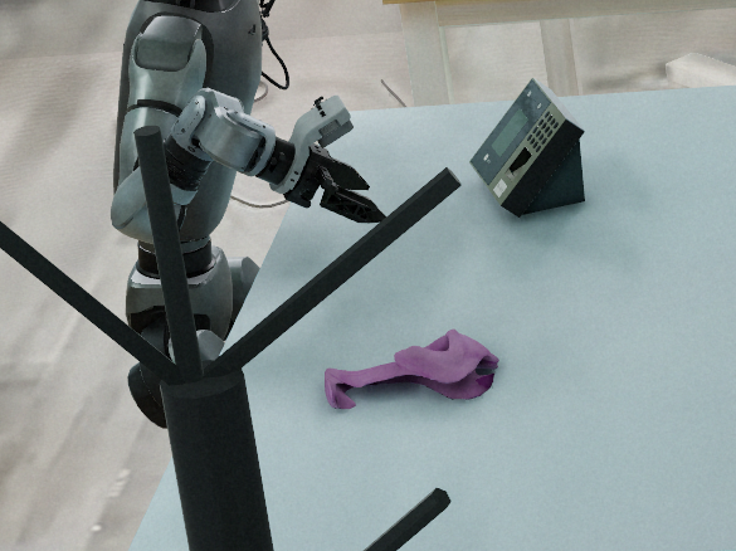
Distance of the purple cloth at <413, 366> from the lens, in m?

4.31 m

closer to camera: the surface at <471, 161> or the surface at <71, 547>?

The surface at <471, 161>

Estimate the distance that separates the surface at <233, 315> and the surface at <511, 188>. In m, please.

0.39 m

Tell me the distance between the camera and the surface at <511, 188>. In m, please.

4.70 m

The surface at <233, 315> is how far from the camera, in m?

4.84 m

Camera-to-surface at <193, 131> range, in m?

4.31 m

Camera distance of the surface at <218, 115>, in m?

4.28 m

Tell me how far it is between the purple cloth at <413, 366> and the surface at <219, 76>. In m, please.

0.45 m

